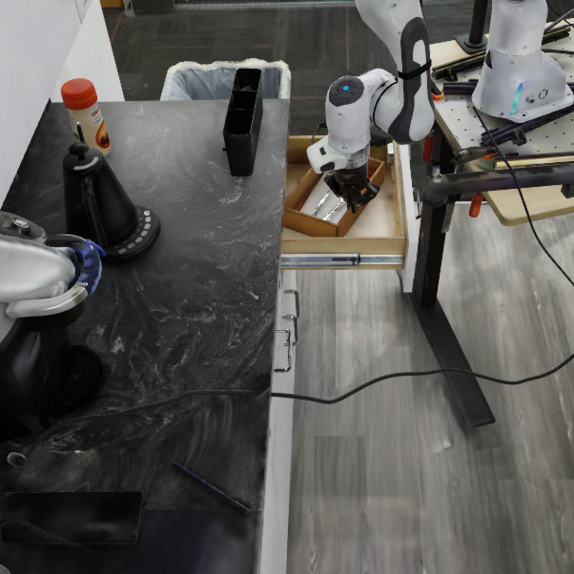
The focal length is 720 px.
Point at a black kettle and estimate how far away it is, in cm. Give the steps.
Pixel: (86, 218)
Opposite edges: (64, 214), (128, 197)
Apparent size = sqrt((128 - 64)^2 + (214 - 197)^2) = 66 px
Actual size: about 12.7 cm
Depth = focal length * actual size / apparent size = 720 * 12.7 / 66 = 138.5 cm
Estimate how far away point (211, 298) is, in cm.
138.2
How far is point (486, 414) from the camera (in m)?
2.092
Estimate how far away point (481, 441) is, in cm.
213.5
